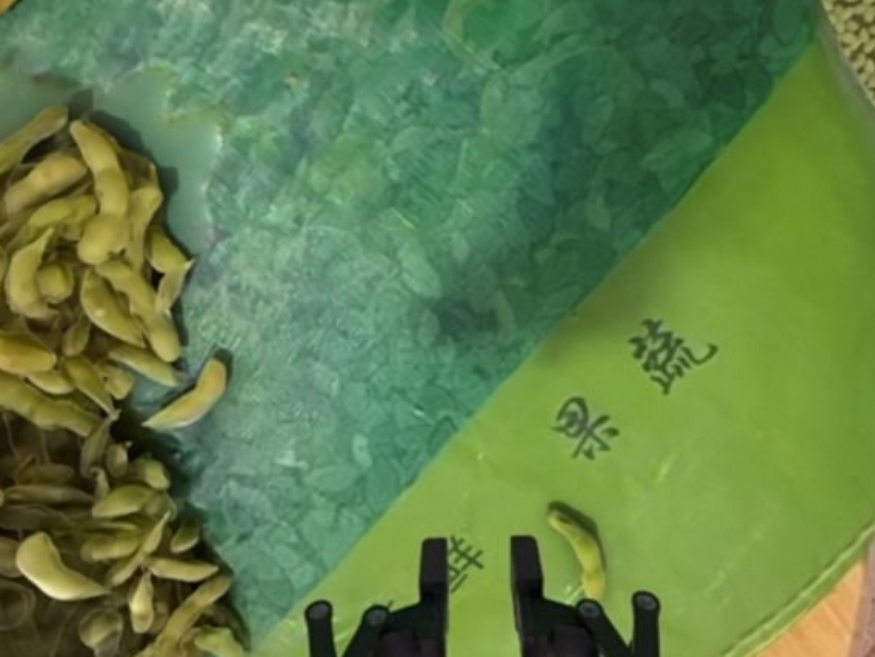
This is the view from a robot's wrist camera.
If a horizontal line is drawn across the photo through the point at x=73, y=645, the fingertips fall above it.
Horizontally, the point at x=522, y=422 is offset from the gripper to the right.
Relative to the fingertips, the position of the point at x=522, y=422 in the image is higher.
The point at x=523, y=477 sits 9.3 cm from the gripper's fingertips.
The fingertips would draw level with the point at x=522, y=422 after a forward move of 8.5 cm.
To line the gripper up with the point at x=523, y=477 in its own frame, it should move 2.5 cm to the right and 2.7 cm down.
